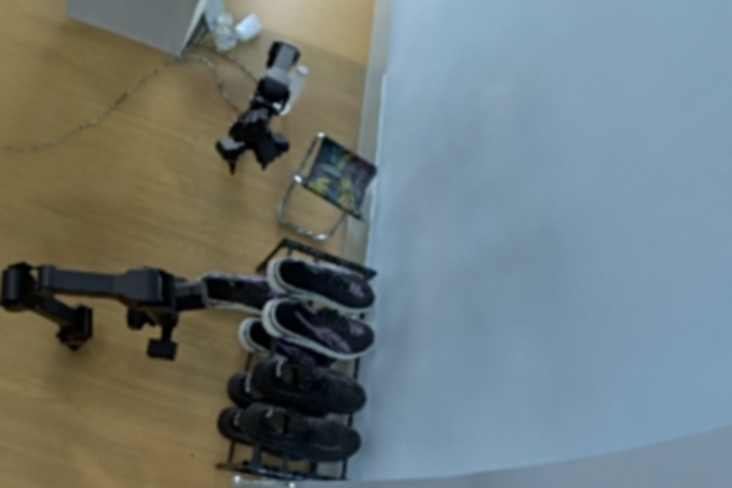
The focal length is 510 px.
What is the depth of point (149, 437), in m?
1.152
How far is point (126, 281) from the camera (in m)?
0.877
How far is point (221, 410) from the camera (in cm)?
125.5
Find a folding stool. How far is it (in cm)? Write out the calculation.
Pixel: (346, 179)
Opposite edges: (310, 237), (350, 150)
Span in pixels = √((350 − 310)² + (237 − 150)²) = 96 px
True span ≈ 29.3 cm
Depth = focal length × true span / span in pixels = 510 × 29.3 / 96 = 155.7 cm
